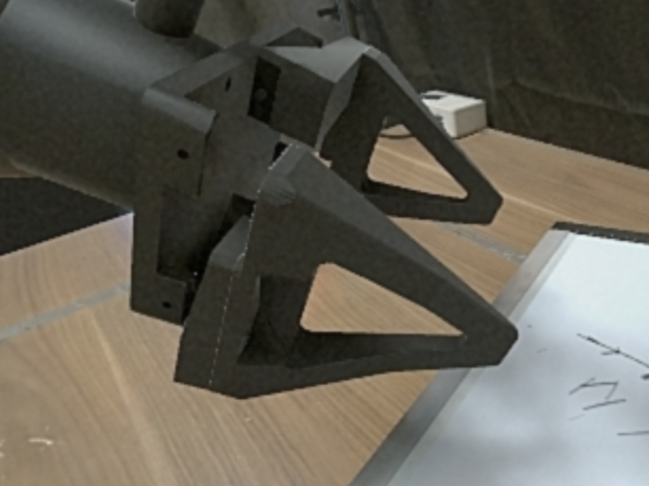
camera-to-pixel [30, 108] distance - 15.5 cm
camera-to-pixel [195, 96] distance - 12.8 cm
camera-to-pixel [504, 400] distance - 15.9 cm
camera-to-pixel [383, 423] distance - 32.5 cm
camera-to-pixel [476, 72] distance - 80.7 cm
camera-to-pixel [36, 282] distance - 67.0 cm
